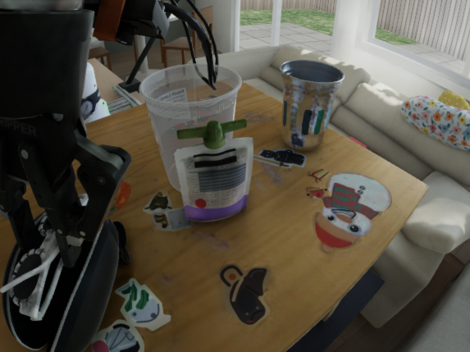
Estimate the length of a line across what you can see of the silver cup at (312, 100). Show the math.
Real size ≈ 14.4 cm
Opposite edges: (312, 60), (312, 150)
Size in pixels = 150 − 60 = 90 px
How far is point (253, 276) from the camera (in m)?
0.257
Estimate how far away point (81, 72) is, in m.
0.118
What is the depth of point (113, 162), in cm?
13.1
